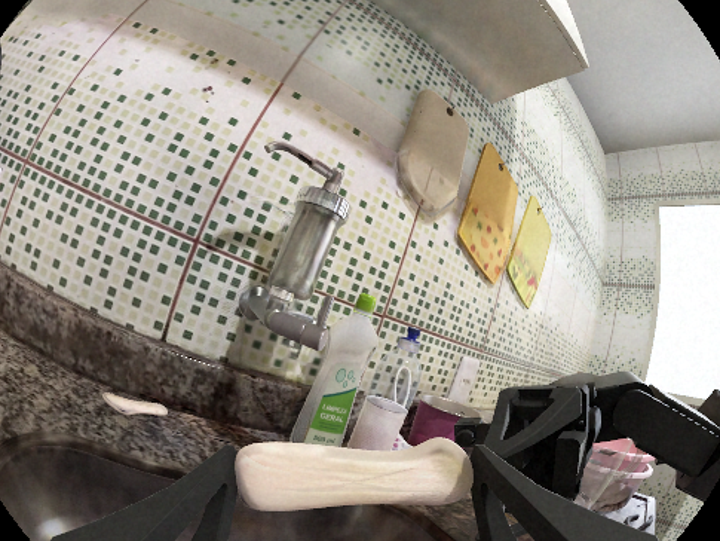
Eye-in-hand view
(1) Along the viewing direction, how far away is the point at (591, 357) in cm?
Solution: 119.7
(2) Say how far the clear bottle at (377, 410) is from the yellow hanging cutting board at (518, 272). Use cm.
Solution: 56.5
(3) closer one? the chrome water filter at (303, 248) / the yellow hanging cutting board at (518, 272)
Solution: chrome water filter
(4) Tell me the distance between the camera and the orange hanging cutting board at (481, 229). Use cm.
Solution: 59.7
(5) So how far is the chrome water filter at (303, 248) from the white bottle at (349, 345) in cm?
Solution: 13.6
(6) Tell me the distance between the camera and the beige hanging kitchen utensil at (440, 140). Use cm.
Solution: 51.5
